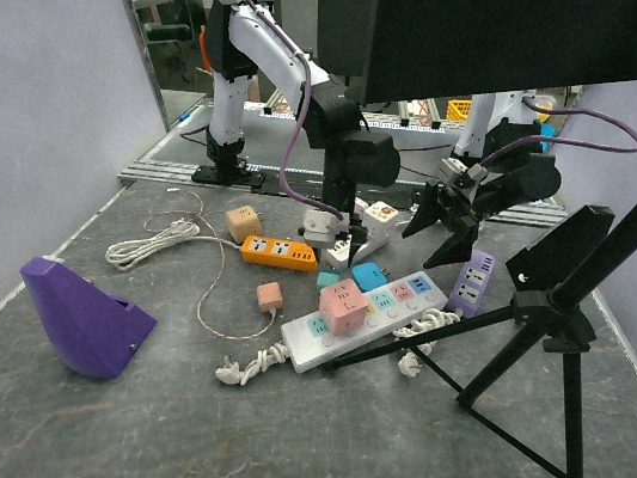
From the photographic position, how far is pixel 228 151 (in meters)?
0.75

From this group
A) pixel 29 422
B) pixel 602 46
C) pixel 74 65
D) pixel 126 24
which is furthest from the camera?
pixel 126 24

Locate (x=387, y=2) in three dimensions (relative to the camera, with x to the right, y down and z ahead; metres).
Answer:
(0.026, -0.086, 0.110)

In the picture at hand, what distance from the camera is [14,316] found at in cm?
54.9

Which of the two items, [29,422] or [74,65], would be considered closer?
[29,422]

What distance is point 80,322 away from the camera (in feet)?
1.35

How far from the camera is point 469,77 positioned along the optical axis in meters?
0.14

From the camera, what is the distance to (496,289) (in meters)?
0.60

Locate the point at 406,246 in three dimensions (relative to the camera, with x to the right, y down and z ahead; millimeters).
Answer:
(204, 18, 687)

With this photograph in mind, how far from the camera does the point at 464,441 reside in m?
0.42

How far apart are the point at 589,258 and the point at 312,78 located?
381 millimetres

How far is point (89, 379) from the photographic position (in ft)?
1.55

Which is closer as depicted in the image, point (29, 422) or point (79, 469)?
point (79, 469)

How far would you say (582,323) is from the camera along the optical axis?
0.25 m

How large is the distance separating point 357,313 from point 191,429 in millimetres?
285

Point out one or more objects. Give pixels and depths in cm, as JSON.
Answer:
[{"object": "orange power strip", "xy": [256, 251], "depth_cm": 62.7}, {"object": "bundled white power cord", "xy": [188, 232], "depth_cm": 67.5}, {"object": "long white power strip", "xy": [404, 301], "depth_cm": 54.5}, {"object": "purple metronome", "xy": [105, 326], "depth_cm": 44.7}, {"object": "tan cube socket adapter", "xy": [249, 220], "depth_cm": 65.8}, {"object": "pink cube socket adapter", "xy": [340, 298], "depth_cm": 48.2}]

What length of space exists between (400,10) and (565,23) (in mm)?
82

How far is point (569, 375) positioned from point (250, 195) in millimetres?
724
